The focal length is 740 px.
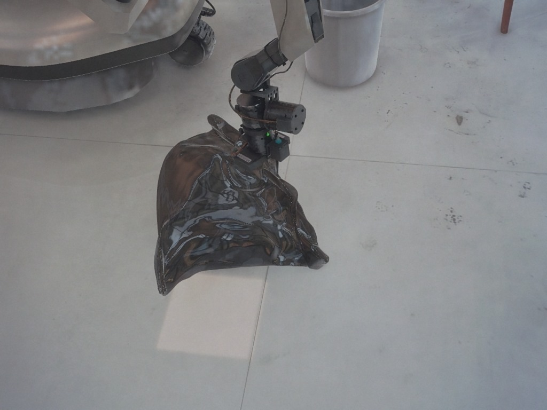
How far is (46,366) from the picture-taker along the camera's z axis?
141.0cm

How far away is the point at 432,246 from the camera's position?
155.3 cm

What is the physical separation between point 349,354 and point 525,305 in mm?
363

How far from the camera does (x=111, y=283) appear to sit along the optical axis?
1530mm

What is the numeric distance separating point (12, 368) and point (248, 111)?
664mm

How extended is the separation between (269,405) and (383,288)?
0.34m

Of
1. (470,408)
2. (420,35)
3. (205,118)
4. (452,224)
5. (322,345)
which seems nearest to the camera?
(470,408)

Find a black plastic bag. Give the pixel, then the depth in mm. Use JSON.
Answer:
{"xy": [208, 217], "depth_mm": 1426}

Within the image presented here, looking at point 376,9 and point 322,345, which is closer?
point 322,345

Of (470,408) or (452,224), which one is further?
(452,224)

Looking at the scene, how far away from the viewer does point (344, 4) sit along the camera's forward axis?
6.335ft

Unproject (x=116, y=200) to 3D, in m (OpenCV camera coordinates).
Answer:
(-0.357, -0.010, 1.682)

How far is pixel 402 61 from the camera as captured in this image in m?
1.96

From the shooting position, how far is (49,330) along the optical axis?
4.798 ft

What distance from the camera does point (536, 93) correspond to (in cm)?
185.2

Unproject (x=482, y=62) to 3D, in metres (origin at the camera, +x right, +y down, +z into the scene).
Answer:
(0.546, -0.373, 1.939)

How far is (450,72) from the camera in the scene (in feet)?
6.29

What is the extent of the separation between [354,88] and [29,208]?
0.85m
